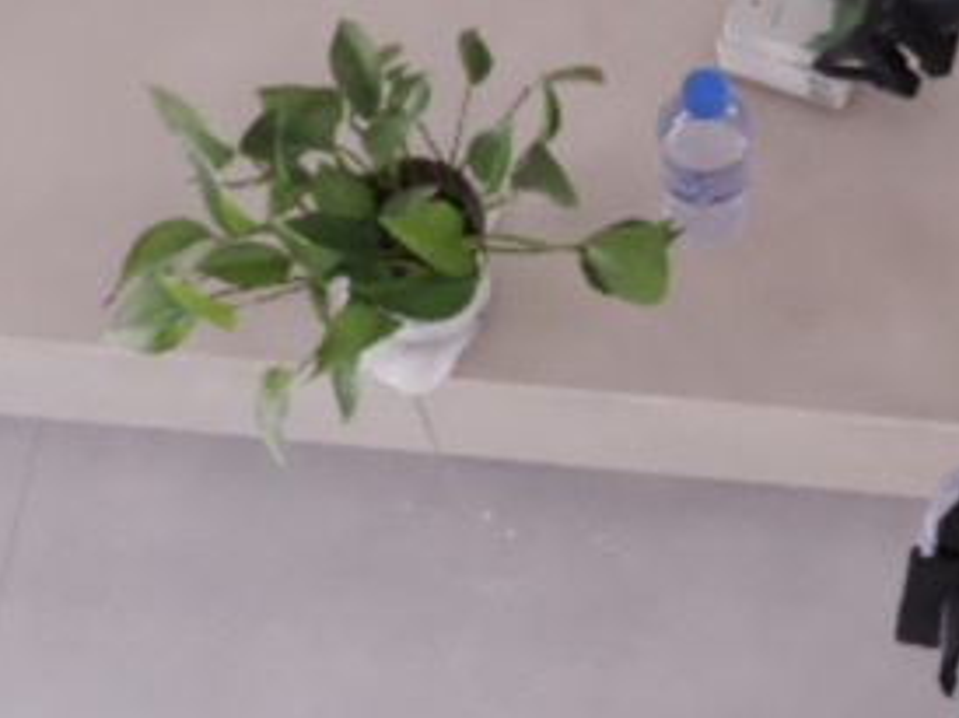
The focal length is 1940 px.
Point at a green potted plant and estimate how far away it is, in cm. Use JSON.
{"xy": [425, 225], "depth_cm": 115.1}
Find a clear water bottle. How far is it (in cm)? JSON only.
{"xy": [698, 190], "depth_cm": 131.4}
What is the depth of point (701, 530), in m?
1.632
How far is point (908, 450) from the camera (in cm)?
145.5
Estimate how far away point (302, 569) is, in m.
1.609
